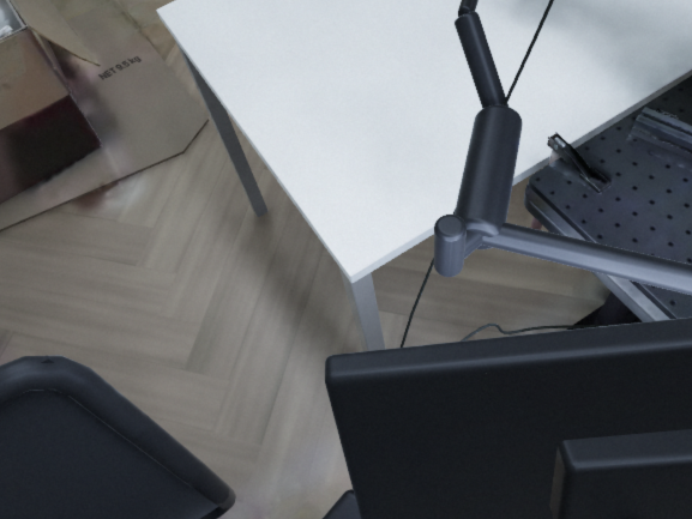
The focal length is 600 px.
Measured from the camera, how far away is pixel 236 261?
70.99 inches

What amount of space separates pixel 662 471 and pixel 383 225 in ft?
2.016

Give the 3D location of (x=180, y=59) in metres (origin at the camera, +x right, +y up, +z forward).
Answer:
(-0.641, 0.775, 2.299)

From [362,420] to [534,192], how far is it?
59.8cm

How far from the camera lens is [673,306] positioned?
0.727m

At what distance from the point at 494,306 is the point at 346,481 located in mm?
601

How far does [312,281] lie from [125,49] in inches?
52.64

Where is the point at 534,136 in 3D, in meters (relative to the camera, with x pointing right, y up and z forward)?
(0.307, 0.201, 0.971)

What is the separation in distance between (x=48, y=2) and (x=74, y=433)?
1994 mm

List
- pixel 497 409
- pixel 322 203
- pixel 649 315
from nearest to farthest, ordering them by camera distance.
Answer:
pixel 497 409, pixel 649 315, pixel 322 203

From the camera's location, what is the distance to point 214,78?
1.142 meters

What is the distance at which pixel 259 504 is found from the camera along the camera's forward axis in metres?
1.449

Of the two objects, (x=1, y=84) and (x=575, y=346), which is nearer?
(x=575, y=346)

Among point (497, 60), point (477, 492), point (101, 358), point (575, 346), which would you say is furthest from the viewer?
point (101, 358)

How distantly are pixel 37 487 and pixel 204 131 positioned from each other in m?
1.670

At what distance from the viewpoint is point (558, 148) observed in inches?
33.33

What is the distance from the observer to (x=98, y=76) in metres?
2.297

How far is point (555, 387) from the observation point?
328 mm

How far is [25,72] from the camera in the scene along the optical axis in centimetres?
174.0

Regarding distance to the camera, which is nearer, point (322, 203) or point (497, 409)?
point (497, 409)

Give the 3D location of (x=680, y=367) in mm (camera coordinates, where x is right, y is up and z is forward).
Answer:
(178, -57, 318)

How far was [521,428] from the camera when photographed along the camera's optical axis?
0.351 meters

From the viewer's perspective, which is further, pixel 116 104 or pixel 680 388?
pixel 116 104
